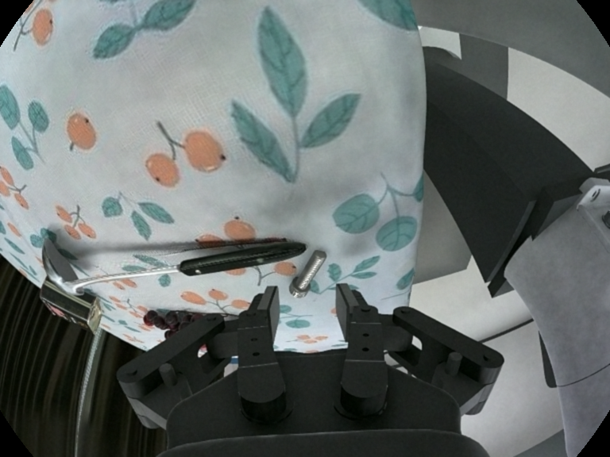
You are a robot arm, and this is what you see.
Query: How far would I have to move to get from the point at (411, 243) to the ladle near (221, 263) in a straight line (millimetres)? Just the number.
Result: 135
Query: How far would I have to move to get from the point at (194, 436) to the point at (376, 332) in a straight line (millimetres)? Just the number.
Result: 68
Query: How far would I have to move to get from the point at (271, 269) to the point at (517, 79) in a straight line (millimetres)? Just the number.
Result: 1098
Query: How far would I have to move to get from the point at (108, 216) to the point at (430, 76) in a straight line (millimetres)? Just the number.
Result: 522
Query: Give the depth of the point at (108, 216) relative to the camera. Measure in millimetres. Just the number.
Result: 139
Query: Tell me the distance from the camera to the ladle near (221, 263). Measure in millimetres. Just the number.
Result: 154
